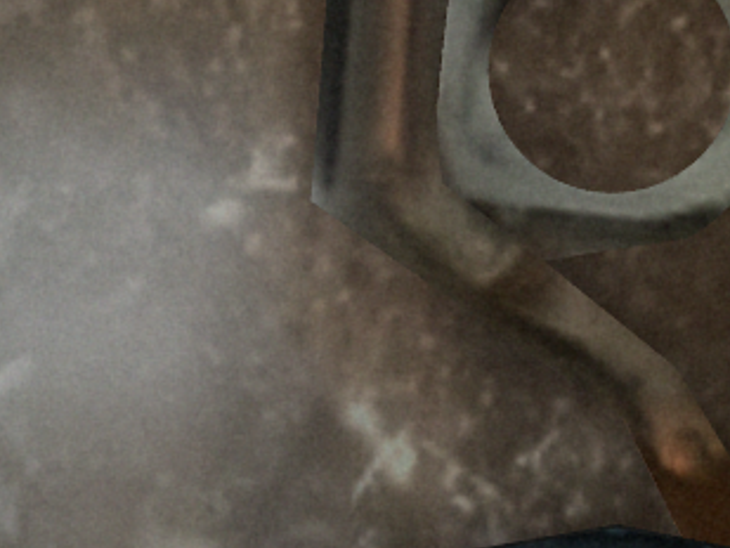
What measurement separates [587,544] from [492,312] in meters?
0.03

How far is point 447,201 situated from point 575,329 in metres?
0.02

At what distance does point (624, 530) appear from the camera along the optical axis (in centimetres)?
24.6

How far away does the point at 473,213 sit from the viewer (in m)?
0.25

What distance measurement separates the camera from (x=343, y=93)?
0.827 ft

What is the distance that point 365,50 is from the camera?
0.25m

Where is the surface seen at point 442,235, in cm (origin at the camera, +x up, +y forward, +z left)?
(0.5, 25.2, -1.0)

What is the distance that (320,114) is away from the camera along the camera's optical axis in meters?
0.25

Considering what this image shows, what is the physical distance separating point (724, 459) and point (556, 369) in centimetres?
2.5

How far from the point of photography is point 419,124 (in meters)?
0.25

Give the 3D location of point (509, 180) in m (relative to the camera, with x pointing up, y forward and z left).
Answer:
(0.012, 0.253, -0.019)

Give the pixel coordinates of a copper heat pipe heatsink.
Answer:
[376, 159]

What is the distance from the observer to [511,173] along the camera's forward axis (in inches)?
9.97

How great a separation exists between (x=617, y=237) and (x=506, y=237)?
15mm

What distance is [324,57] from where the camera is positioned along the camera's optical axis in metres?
0.25
